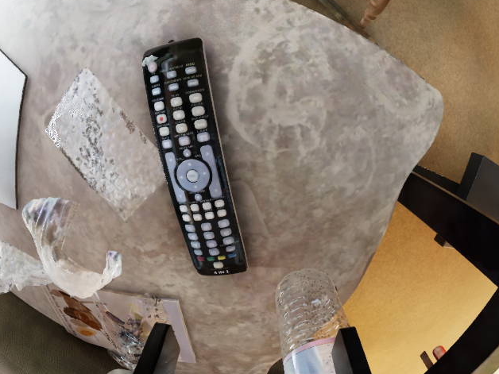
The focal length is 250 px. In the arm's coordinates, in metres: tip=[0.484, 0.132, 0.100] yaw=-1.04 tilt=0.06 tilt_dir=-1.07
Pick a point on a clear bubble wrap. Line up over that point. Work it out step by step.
Clear bubble wrap: pixel (100, 149)
Going straight down, the gripper lands at: (251, 205)
Gap right in the picture ≈ -0.132 m
Gap up in the picture ≈ 0.056 m
Picture right, in the arm's axes = (cos(yaw), sin(yaw)) = (cos(-1.04), sin(-1.04)) = (0.506, -0.862)
Picture up, in the arm's axes = (-sin(yaw), cos(yaw)) = (0.862, 0.506)
Move = gap right · picture right + gap up · picture up = -0.132 · (0.506, -0.862) + 0.056 · (0.862, 0.506) = (-0.019, 0.142) m
New position = tip + move = (0.484, 0.132) + (-0.019, 0.142) = (0.465, 0.274) m
Length of the move = √((-0.019)² + 0.142²) = 0.143 m
Already lined up (within 0.02 m)? 0.143 ≥ 0.02, so no
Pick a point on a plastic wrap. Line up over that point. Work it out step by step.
Plastic wrap: pixel (78, 279)
Going straight down, the gripper lands at: (251, 205)
Gap right in the picture ≈ -0.153 m
Gap up in the picture ≈ -0.046 m
Picture right, in the arm's axes = (cos(yaw), sin(yaw)) = (cos(-1.04), sin(-1.04)) = (0.506, -0.862)
Picture up, in the arm's axes = (-sin(yaw), cos(yaw)) = (0.862, 0.506)
Move = gap right · picture right + gap up · picture up = -0.153 · (0.506, -0.862) + (-0.046) · (0.862, 0.506) = (-0.117, 0.109) m
New position = tip + move = (0.484, 0.132) + (-0.117, 0.109) = (0.367, 0.241) m
Length of the move = √((-0.117)² + 0.109²) = 0.160 m
Already lined up (within 0.02 m)? 0.160 ≥ 0.02, so no
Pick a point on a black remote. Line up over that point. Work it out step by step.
Black remote: pixel (176, 111)
Going straight down, the gripper lands at: (251, 205)
Gap right in the picture ≈ -0.052 m
Gap up in the picture ≈ 0.086 m
Picture right, in the arm's axes = (cos(yaw), sin(yaw)) = (cos(-1.04), sin(-1.04)) = (0.506, -0.862)
Picture up, in the arm's axes = (-sin(yaw), cos(yaw)) = (0.862, 0.506)
Move = gap right · picture right + gap up · picture up = -0.052 · (0.506, -0.862) + 0.086 · (0.862, 0.506) = (0.048, 0.088) m
New position = tip + move = (0.484, 0.132) + (0.048, 0.088) = (0.532, 0.220) m
Length of the move = √(0.048² + 0.088²) = 0.100 m
Already lined up (within 0.02 m)? 0.100 ≥ 0.02, so no
